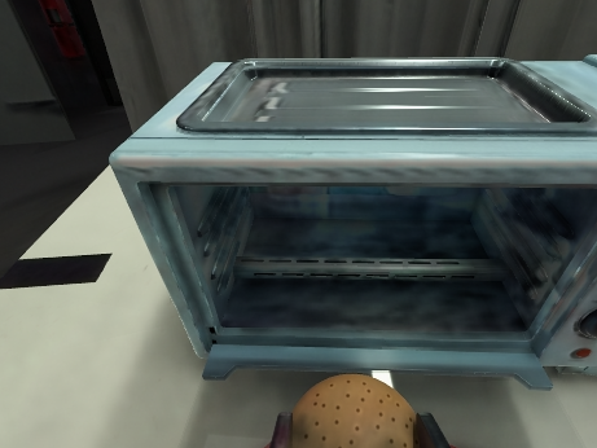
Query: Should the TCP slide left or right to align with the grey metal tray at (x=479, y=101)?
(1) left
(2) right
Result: 2
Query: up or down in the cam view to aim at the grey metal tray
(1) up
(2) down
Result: 1
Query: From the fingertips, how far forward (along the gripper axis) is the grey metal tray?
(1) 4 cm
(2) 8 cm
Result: 2
